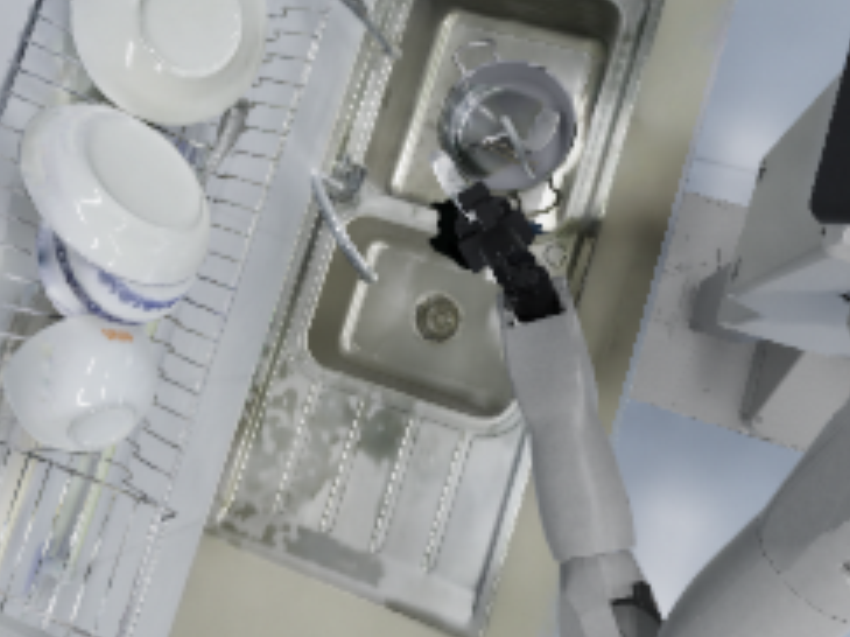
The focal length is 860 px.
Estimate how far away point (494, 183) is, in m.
1.71
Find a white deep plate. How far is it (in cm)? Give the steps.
Position in the image: (92, 187)
Edges: (36, 112), (197, 272)
Size in the image = √((197 − 36)² + (272 − 112)²) = 227 px
True size ≈ 20.1 cm
Depth = focal length × true size ÷ size in the image = 860 × 20.1 ÷ 227 = 76.1 cm
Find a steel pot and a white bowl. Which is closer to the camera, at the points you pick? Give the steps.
Steel pot: at (463, 110), depth ≈ 175.1 cm
White bowl: at (96, 383), depth ≈ 76.8 cm
Comparison: 76.8 < 175.1
Closer: white bowl
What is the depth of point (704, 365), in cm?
194.8
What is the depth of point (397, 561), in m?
1.44
